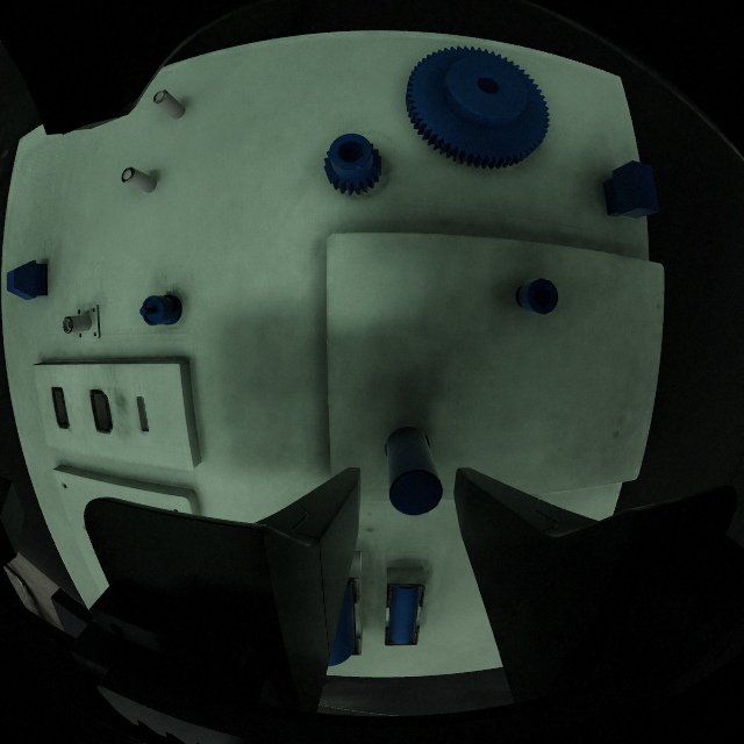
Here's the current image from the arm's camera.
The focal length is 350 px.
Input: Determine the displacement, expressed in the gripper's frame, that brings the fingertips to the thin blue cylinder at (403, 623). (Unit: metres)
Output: right: 0.005, down: 0.104, forward: 0.028
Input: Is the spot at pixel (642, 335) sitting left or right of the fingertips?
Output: right
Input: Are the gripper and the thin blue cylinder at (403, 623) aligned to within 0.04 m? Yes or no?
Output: No.
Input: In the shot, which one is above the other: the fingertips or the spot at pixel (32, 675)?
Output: The fingertips.
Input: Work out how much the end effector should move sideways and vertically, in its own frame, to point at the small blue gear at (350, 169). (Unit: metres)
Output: left: 0.019, up: 0.104
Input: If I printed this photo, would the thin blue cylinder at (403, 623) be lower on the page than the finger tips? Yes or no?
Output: Yes.
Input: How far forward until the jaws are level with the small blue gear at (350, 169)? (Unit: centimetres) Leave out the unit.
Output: 2.0
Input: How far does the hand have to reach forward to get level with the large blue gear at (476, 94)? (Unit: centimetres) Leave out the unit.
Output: 1.9
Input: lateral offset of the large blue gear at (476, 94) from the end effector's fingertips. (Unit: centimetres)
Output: right: 2.8
